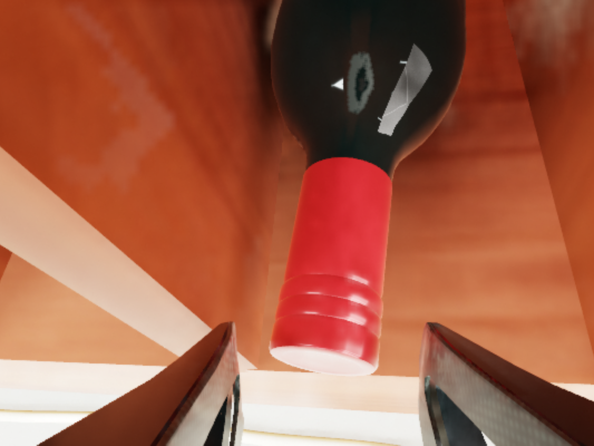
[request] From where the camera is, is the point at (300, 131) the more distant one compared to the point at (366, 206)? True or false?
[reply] true
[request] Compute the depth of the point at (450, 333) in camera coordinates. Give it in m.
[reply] around 0.094 m
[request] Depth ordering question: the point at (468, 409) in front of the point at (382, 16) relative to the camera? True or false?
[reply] true
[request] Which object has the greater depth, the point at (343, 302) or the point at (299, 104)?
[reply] the point at (299, 104)
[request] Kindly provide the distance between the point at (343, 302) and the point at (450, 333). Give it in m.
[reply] around 0.024 m
